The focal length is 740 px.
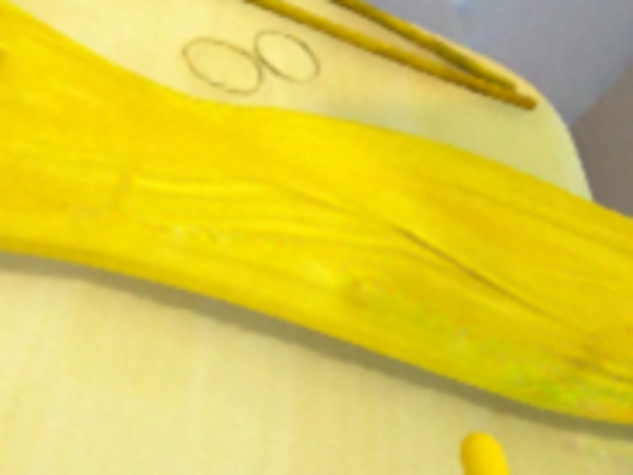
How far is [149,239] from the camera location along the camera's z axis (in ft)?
0.641

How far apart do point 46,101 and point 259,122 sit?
0.068 metres

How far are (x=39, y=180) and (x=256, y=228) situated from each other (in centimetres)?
6.0

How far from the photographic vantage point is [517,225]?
0.248 metres

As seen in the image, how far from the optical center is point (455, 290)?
0.223 meters

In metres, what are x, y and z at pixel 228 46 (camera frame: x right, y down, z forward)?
(-0.038, -0.081, 0.305)

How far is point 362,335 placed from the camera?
220mm

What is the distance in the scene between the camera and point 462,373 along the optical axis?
233 mm

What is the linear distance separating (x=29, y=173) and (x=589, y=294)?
0.578 feet

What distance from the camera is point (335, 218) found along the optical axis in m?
0.214

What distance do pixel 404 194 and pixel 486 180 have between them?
0.128 ft

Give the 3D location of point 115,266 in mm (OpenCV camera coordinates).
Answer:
(-57, 8, 201)

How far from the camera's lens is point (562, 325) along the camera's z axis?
9.37 inches

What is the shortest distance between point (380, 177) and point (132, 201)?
0.078 metres

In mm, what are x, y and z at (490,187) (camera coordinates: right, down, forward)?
(56, -17, 252)

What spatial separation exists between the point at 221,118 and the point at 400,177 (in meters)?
0.059

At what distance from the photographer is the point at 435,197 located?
9.26 inches

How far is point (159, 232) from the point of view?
0.644ft
